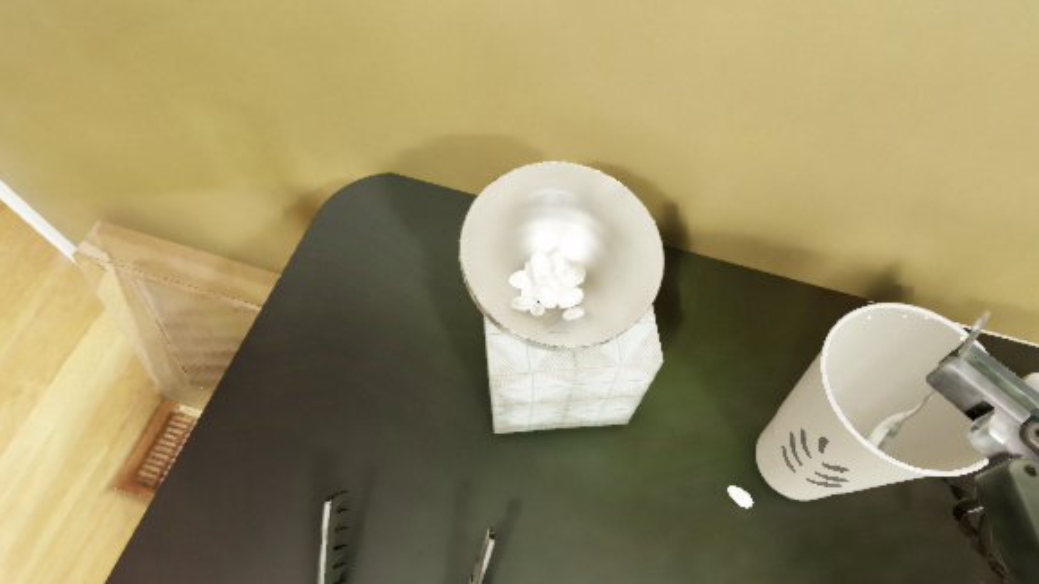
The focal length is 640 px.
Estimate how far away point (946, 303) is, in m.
0.535
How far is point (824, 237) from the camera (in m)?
0.514
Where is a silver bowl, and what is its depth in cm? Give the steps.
Position in the image: (572, 199)
Endpoints: (488, 184), (631, 327)
Apparent span = √((631 − 488)² + (327 − 184)²) = 202 px
Real span ≈ 12.3 cm
Depth = focal length × real span ÷ apparent span = 640 × 12.3 ÷ 202 = 39.0 cm
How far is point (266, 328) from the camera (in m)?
0.550
